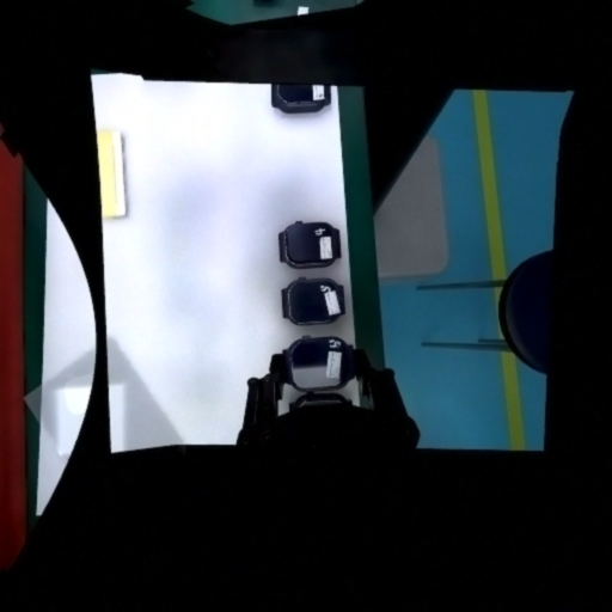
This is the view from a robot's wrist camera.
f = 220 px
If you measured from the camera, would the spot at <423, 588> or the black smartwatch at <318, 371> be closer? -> The spot at <423, 588>
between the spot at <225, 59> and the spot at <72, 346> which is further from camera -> The spot at <72, 346>
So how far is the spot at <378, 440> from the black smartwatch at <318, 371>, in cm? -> Approximately 7.1 centimetres
